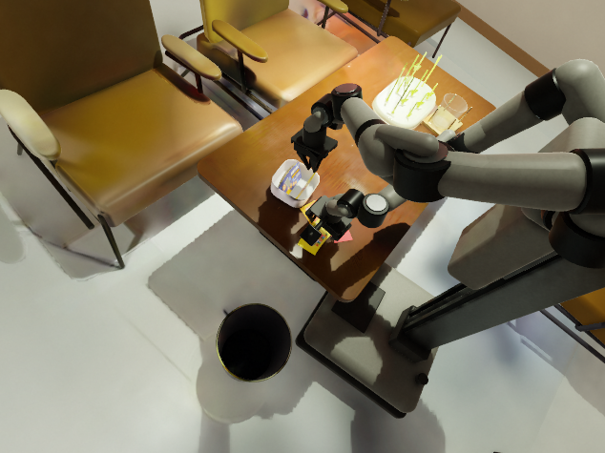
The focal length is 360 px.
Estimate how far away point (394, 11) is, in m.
2.208
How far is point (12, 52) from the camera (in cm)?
112.2
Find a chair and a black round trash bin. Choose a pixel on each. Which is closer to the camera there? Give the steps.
Chair: at (117, 148), depth: about 126.8 cm
Black round trash bin: at (250, 348), depth: about 141.6 cm
Compare the depths: 126.8 < 141.6
Closer: chair
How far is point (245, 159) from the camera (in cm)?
112.3
